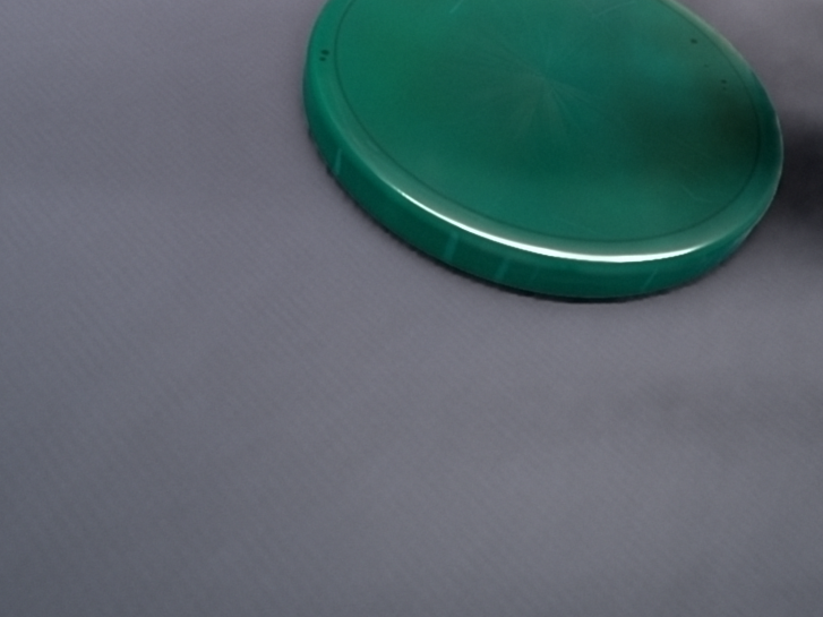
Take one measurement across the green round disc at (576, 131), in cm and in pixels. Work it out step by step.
True span: about 8.1 cm
Edge pixels: (307, 42), (772, 197)
Span in pixels = sqrt((772 - 307)^2 + (197 - 42)^2) = 490 px
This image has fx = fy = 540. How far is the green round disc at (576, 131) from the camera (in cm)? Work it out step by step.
Depth = focal length * true span / span in pixels = 540 * 8.1 / 490 = 8.9 cm
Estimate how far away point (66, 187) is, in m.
0.082
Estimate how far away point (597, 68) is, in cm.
10.2
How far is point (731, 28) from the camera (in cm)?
12.6
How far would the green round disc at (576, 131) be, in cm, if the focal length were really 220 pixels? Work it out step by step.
Depth = focal length * true span / span in pixels = 220 * 8.1 / 490 = 3.6 cm
